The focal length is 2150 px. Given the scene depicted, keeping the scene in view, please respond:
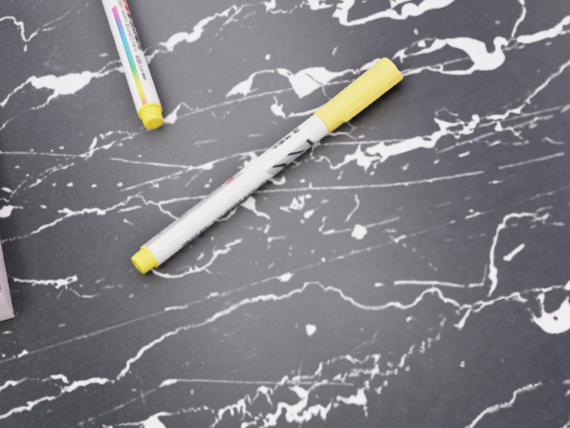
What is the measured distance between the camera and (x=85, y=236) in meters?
0.909

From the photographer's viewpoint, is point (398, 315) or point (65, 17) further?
point (65, 17)

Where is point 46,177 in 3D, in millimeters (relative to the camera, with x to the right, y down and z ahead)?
(-103, -16, 926)

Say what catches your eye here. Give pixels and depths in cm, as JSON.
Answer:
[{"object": "white pen", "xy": [148, 97], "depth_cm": 92.7}, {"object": "yellow cap", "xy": [350, 107], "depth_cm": 91.4}]

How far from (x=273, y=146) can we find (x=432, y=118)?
0.070 m

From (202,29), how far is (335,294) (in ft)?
0.489

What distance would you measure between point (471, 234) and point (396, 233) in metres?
0.031

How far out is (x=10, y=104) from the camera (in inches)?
37.31

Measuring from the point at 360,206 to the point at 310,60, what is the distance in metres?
0.078

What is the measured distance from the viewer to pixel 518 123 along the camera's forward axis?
0.910m

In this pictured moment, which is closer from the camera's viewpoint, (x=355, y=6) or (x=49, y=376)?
(x=49, y=376)

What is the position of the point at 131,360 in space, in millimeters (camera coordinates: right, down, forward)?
(-63, 60, 876)

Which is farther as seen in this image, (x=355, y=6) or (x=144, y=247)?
(x=355, y=6)

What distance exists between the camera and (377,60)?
935mm

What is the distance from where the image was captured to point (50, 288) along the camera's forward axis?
0.898 m

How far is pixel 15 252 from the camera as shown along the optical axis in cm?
90.9

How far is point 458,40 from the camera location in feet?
3.067

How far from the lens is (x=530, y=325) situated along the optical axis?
33.92 inches
